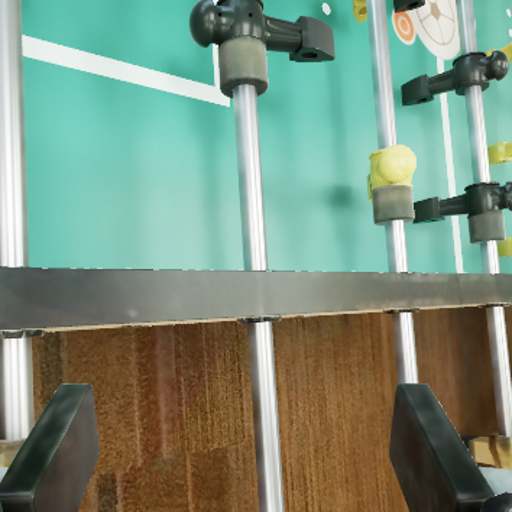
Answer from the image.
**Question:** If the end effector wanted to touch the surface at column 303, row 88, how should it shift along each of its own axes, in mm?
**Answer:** You'd move 56 millimetres to the right, 66 millimetres up and 408 millimetres forward.

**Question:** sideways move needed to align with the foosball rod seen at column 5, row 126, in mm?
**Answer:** Should be 112 millimetres to the left.

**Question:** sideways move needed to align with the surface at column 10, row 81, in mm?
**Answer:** Should be 110 millimetres to the left.

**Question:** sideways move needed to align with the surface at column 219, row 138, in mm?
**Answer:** Should be 20 millimetres to the left.

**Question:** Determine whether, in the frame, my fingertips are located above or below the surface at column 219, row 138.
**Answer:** In the frame, the fingertips are below the surface at column 219, row 138.

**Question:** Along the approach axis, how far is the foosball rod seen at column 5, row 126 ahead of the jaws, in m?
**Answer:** That'd be 0.140 metres.

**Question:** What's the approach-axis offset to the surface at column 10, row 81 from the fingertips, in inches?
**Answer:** Roughly 5.9 inches.

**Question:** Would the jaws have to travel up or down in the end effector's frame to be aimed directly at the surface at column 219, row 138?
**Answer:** The gripper should go up.

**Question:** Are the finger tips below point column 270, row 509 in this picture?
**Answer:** No.

